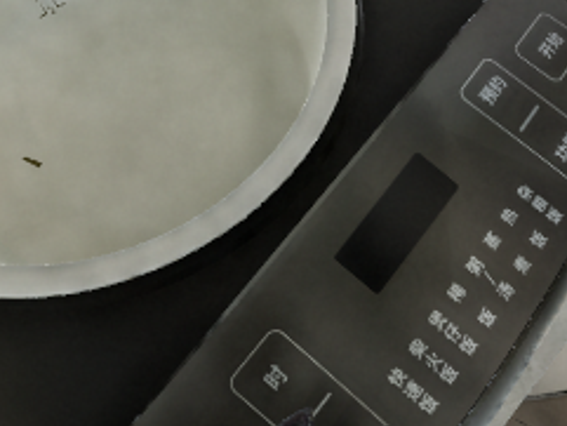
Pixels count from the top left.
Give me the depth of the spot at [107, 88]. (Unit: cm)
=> 32.2
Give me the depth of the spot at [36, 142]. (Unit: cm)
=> 31.1
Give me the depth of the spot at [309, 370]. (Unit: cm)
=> 13.9
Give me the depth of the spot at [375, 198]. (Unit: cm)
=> 15.0
